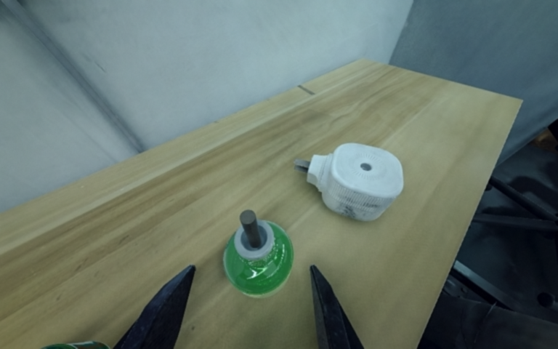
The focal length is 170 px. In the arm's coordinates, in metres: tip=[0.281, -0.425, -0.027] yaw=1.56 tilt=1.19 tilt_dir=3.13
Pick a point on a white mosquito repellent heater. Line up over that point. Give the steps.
White mosquito repellent heater: pixel (358, 182)
Where the gripper would land: (259, 276)
Error right in the picture ≈ 0.072 m
Error up in the picture ≈ 0.055 m
Picture right, in the arm's axes = (cos(yaw), sin(yaw)) = (cos(1.56), sin(1.56)) = (0.011, 1.000)
Picture up, in the arm's axes = (-sin(yaw), cos(yaw)) = (-1.000, 0.011)
Move = error right × picture right + error up × picture up = 0.072 × (0.011, 1.000) + 0.055 × (-1.000, 0.011) = (-0.054, 0.073) m
New position = tip + move = (0.281, -0.425) + (-0.054, 0.073) = (0.227, -0.352) m
Distance to move = √((-0.054)² + 0.073²) = 0.091 m
Lined up already (within 0.02 m)? 0.091 ≥ 0.02, so no
